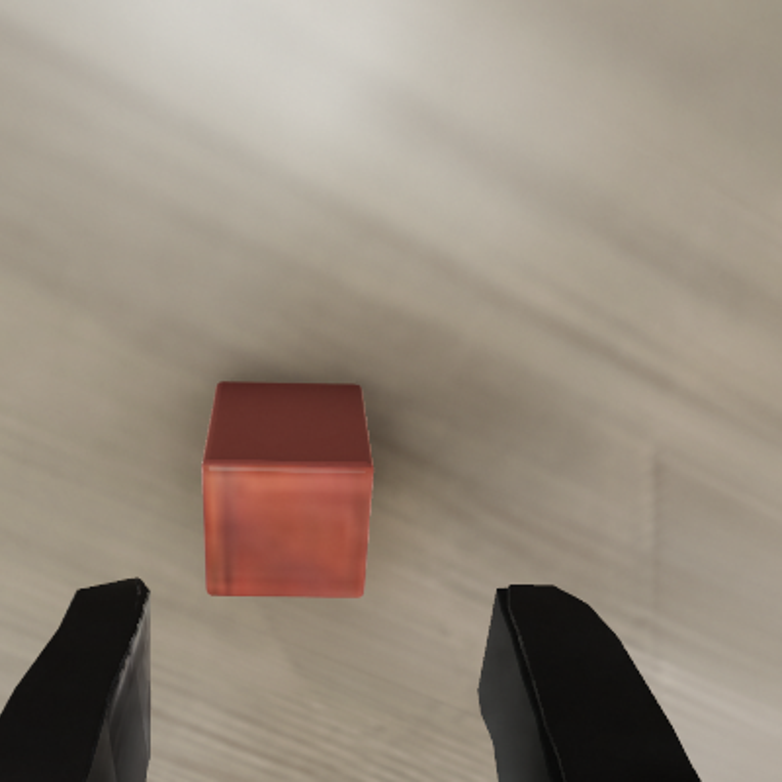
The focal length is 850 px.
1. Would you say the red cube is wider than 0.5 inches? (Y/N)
Y.
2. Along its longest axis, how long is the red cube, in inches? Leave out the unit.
1.6
